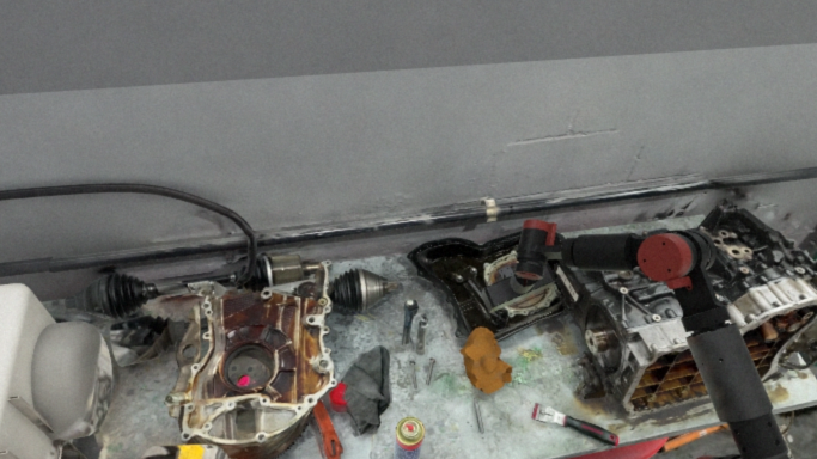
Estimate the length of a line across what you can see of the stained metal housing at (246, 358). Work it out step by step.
Actual size ≈ 29.2 cm
Edges: (179, 368), (328, 347)
Size in pixels = √((328 - 179)² + (368 - 347)²) = 150 px
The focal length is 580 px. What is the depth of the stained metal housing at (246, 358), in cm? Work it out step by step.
Distance from the camera = focal length × actual size / size in pixels = 580 × 29.2 / 150 = 112.9 cm
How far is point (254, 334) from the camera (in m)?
1.21
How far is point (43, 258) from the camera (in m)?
1.24
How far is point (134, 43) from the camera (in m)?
0.96
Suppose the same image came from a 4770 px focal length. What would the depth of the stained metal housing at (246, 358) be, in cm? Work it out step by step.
Distance from the camera = focal length × actual size / size in pixels = 4770 × 29.2 / 150 = 928.6 cm
